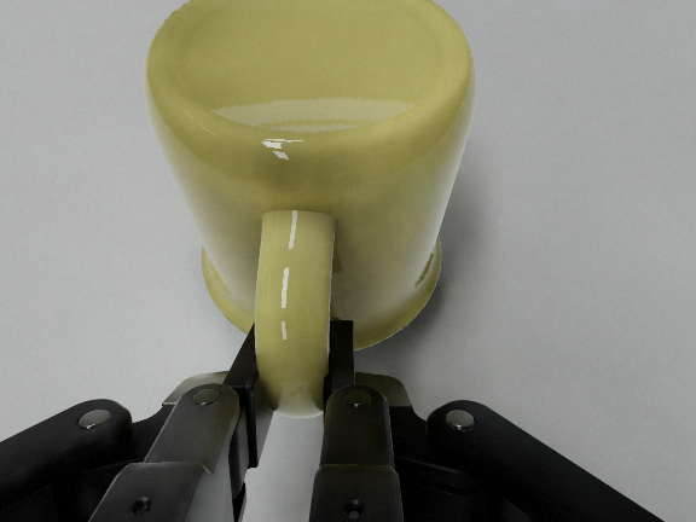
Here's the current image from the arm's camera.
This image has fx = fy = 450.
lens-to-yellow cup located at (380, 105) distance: 0.103 m
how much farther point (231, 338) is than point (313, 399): 0.089 m
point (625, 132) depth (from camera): 0.217 m
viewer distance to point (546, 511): 0.063 m
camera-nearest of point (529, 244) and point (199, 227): Point (199, 227)
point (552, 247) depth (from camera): 0.202 m
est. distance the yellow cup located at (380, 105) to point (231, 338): 0.127 m
